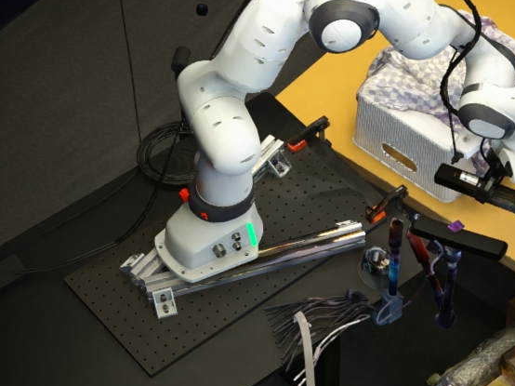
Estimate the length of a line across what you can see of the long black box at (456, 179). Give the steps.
Physical size ≈ 4.8 cm
Endpoints: (453, 190), (461, 169)
Size in pixels = √((461 − 453)² + (190 − 169)²) = 22 px
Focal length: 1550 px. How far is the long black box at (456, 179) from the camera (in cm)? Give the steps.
Distance = focal length × physical size ÷ size in pixels = 1550 × 4.8 ÷ 22 = 338.2 cm
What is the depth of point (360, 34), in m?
2.671
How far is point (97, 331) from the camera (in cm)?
307.1
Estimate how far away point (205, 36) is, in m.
4.795
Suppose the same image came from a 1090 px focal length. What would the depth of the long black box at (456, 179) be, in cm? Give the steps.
Distance = focal length × physical size ÷ size in pixels = 1090 × 4.8 ÷ 22 = 237.8 cm
